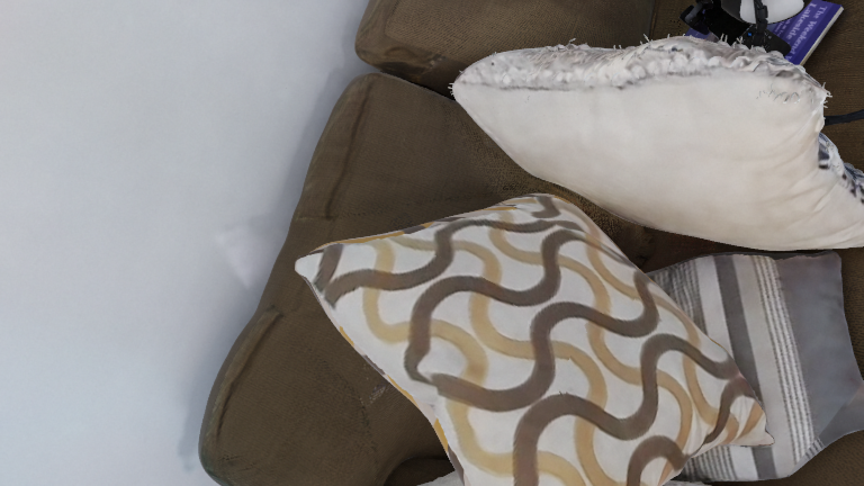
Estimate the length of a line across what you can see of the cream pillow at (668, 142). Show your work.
Actual size ≈ 40.3 cm
Edges: (495, 142), (832, 142)
Apparent size = 832 - 495 = 337 px
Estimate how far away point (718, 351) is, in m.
0.795
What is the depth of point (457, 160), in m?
1.101
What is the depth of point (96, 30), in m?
1.051
